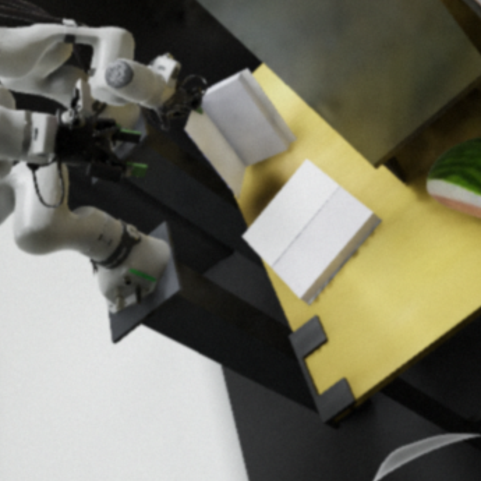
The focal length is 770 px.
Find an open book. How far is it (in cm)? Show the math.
Location: (292, 227)
Edge pixels: (276, 271), (344, 189)
Apparent span = √((344 − 276)² + (271 − 189)²) = 107 px
Physical span ≈ 26.2 cm
Depth = focal length × physical span / apparent span = 770 × 26.2 / 107 = 188.5 cm
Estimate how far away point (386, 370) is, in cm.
161.0
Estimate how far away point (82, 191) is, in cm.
287.4
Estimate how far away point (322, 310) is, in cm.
179.9
